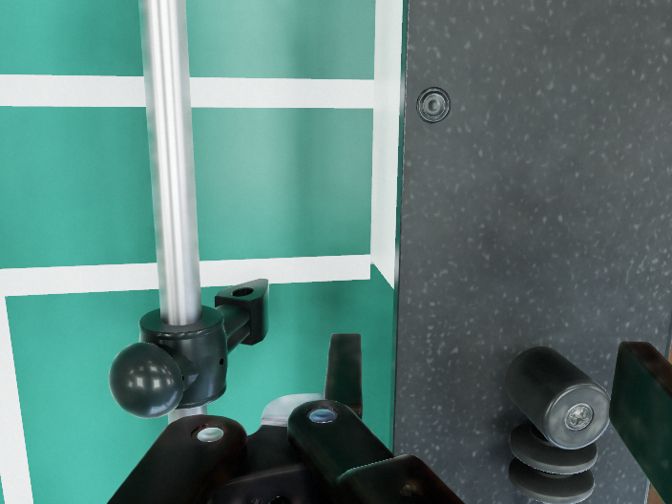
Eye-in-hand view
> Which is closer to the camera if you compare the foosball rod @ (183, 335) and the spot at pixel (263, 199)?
The foosball rod @ (183, 335).
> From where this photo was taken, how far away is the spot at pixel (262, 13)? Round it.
32 cm.
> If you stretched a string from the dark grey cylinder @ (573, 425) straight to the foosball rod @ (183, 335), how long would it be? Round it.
14 cm.
